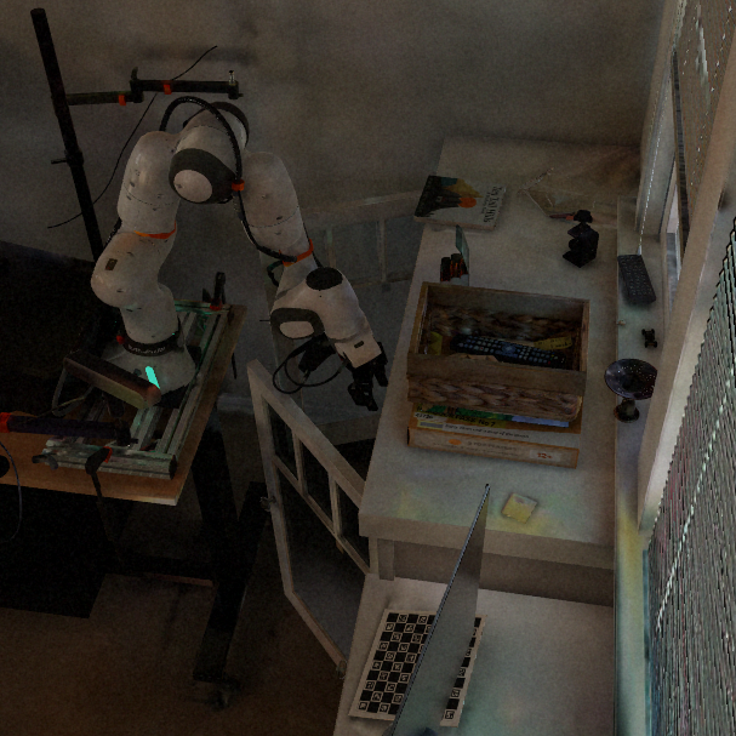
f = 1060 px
**Question:** What's the spatial distance between the orange brown game box at (514,456) and the monitor at (418,714)? Reply in plain English.
**Answer:** Roughly 0.56 m in a straight line.

**Question:** What's the spatial distance between the spot at (408,417) and the spot at (336,295)? Reply in plain English.
**Answer:** Roughly 0.28 m in a straight line.

**Question:** What's the spatial distance between the dark wide-rimmed pedestal at (632,393) and the book at (468,207)? Reply in plain English.
**Answer:** Roughly 0.75 m in a straight line.

**Question:** What's the spatial distance between the spot at (410,307) and the brown woven basket at (491,394)? Reply in plain English.
**Answer:** Roughly 0.39 m in a straight line.

**Question:** What's the spatial distance between the spot at (53,486) and the spot at (432,101)? Reply in plain English.
**Answer:** Roughly 1.25 m in a straight line.

**Question:** What's the spatial distance between the spot at (317,169) and the spot at (473,227)? Reply in plain English.
**Answer:** Roughly 0.59 m in a straight line.

**Question:** Does the dark wide-rimmed pedestal at (632,393) appear closer to the camera than the book at (468,207) in this picture?
**Answer:** yep

**Question:** What's the range from the camera to the orange brown game box at (514,456)? Reply in plain English.
**Answer:** Roughly 1.84 m.

